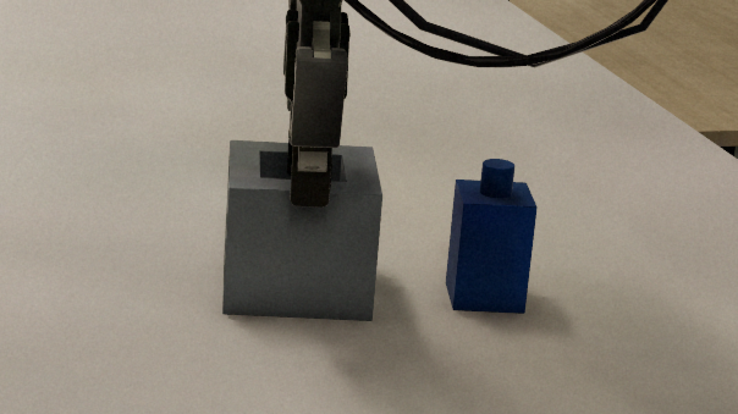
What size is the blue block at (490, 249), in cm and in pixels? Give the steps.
Physical span ≈ 9.3 cm
Opposite edges: (484, 311), (499, 158)
Span in the image = √((499 − 484)² + (311 − 158)²) = 154 px
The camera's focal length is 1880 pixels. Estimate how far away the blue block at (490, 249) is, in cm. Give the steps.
Depth = focal length × physical span ÷ span in the image = 1880 × 9.3 ÷ 154 = 113.5 cm
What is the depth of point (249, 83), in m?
1.58
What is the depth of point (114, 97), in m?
1.53
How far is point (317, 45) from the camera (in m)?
1.02
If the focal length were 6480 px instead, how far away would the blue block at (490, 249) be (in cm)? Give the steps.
Depth = focal length × physical span ÷ span in the image = 6480 × 9.3 ÷ 154 = 391.3 cm
